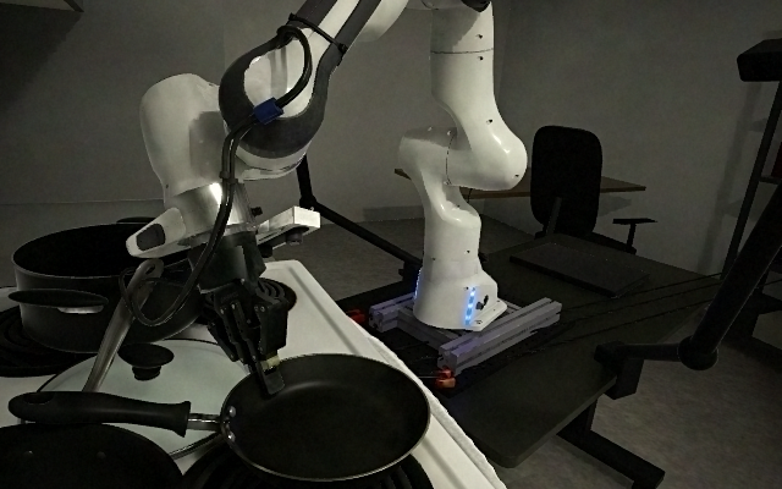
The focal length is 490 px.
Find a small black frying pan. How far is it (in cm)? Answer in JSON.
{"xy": [351, 413], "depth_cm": 53.3}
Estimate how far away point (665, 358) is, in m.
0.751
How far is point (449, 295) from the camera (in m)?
0.973
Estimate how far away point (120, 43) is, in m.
1.210
